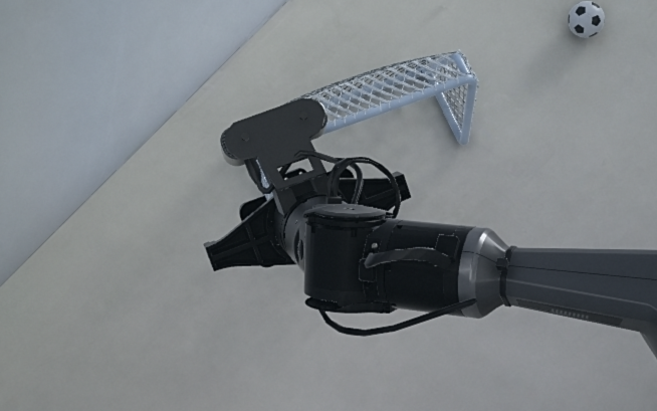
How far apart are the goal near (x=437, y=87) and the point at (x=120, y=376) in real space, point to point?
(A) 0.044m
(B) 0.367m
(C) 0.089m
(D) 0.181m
B

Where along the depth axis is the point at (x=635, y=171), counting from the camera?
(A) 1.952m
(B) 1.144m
B

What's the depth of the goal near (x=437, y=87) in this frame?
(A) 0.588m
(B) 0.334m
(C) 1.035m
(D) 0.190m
C

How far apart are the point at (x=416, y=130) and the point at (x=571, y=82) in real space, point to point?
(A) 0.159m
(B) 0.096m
A

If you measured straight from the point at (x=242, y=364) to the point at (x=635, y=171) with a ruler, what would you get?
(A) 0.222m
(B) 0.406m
B

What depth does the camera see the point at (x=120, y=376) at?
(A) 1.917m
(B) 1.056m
B

